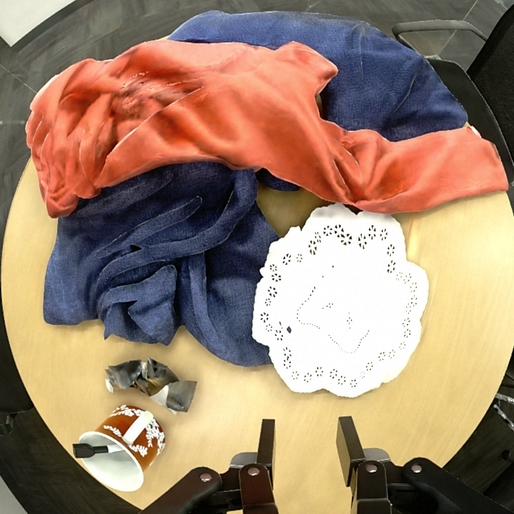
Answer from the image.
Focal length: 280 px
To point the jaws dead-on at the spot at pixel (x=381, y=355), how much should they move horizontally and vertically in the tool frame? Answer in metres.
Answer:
The alignment correction needed for the spot at pixel (x=381, y=355) in the gripper's frame is 0.110 m right and 0.046 m down.
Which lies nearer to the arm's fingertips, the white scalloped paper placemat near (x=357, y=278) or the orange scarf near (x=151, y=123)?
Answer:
Pretty sure it's the white scalloped paper placemat.
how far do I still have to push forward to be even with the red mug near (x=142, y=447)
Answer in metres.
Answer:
About 0.108 m.
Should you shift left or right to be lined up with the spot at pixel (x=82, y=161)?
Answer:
Left, that's it.
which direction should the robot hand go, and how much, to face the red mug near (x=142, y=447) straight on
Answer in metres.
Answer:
The move is 0.186 m left and 0.146 m down.
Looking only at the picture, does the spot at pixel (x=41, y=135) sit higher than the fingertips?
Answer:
Yes.
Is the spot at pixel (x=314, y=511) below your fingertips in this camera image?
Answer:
Yes.
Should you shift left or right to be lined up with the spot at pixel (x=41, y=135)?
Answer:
Should be left.
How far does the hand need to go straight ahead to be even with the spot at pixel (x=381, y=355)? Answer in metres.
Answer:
0.197 m ahead.
